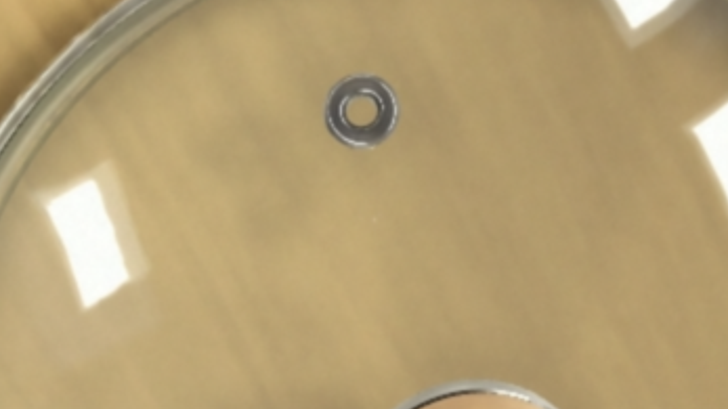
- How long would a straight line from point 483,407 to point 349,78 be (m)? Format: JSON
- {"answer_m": 0.048}
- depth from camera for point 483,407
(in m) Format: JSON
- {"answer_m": 0.183}
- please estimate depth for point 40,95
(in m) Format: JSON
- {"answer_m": 0.197}
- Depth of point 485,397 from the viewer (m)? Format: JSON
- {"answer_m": 0.188}
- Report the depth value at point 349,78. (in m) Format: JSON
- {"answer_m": 0.193}
